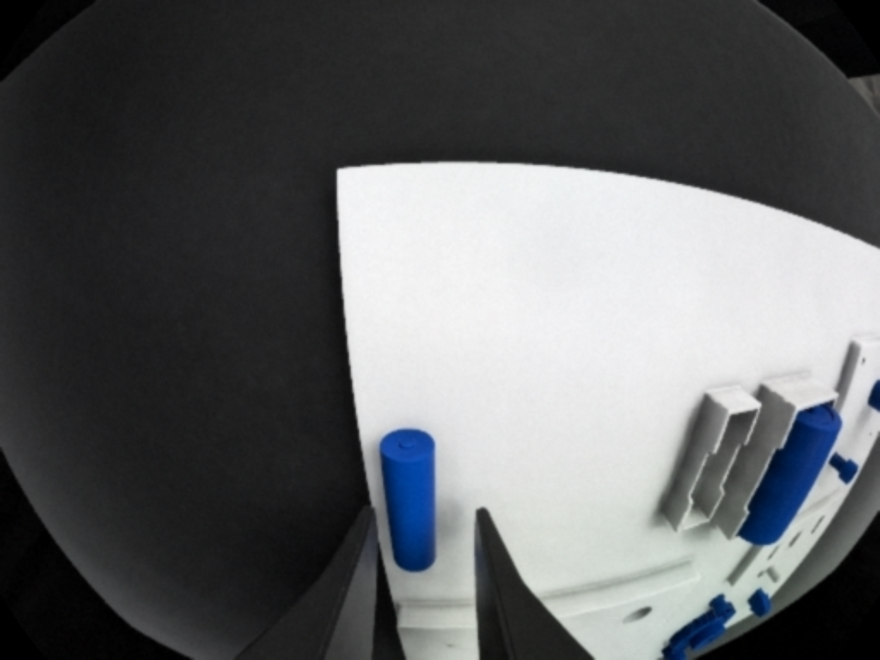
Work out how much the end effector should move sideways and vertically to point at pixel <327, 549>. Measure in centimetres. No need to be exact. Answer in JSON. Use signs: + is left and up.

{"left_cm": 4, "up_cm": -4}

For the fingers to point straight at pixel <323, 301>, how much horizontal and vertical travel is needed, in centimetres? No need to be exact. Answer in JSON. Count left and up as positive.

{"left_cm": 3, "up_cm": 6}

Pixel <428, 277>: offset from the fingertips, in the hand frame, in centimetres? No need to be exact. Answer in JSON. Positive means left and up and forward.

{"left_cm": 0, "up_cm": 7, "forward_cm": 1}

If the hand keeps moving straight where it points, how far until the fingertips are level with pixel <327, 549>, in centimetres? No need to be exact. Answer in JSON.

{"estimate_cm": 3}

